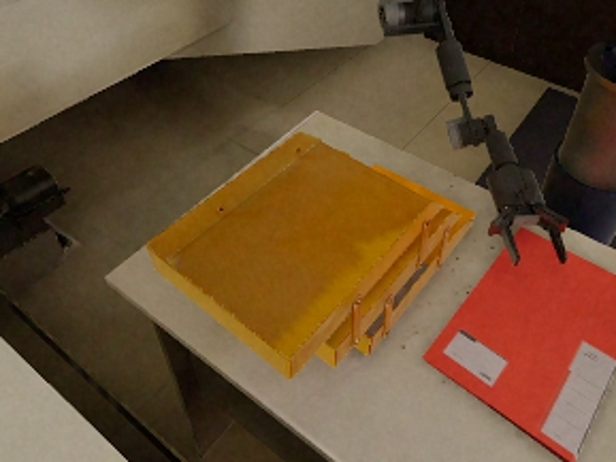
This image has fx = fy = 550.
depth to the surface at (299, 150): 36.1 inches.
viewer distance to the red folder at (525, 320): 36.2 inches.
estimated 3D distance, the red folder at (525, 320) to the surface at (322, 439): 14.7 inches.
